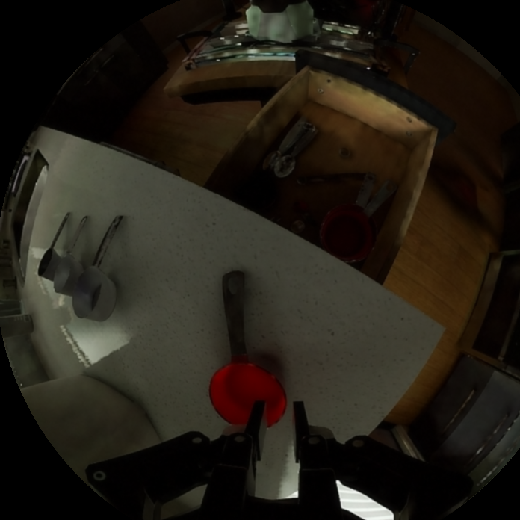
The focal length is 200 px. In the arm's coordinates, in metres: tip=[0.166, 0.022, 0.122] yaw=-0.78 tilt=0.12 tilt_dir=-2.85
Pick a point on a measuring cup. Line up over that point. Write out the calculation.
Measuring cup: at (243, 374)
Spot straight below the gripper: (282, 392)
Error right in the image ≈ -0.039 m
Error up in the image ≈ -0.003 m
Image right, in the arm's axes = (cos(yaw), sin(yaw)) = (cos(-0.78), sin(-0.78)) = (0.711, -0.703)
Image up, in the arm's axes = (-sin(yaw), cos(yaw)) = (0.703, 0.711)
Move = error right × image right + error up × image up = -0.039 × (0.711, -0.703) + (-0.003) × (0.703, 0.711) = (-0.030, 0.025) m
Goal = tip + move = (0.166, 0.022) + (-0.030, 0.025) = (0.136, 0.047) m
Distance to move = √((-0.030)² + 0.025²) = 0.039 m
Lined up already (within 0.02 m)? 0.039 ≥ 0.02, so no
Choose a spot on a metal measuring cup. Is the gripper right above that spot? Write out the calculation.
Metal measuring cup: at (91, 293)
Spot straight below the gripper: (282, 392)
Error right in the image ≈ -0.244 m
Error up in the image ≈ 0.064 m
Image right, in the arm's axes = (cos(yaw), sin(yaw)) = (cos(-0.78), sin(-0.78)) = (0.711, -0.703)
Image up, in the arm's axes = (-sin(yaw), cos(yaw)) = (0.703, 0.711)
Move = error right × image right + error up × image up = -0.244 × (0.711, -0.703) + 0.064 × (0.703, 0.711) = (-0.128, 0.217) m
Goal = tip + move = (0.166, 0.022) + (-0.128, 0.217) = (0.038, 0.239) m
Distance to move = √((-0.128)² + 0.217²) = 0.252 m
Lined up (within 0.02 m)? 0.252 ≥ 0.02, so no
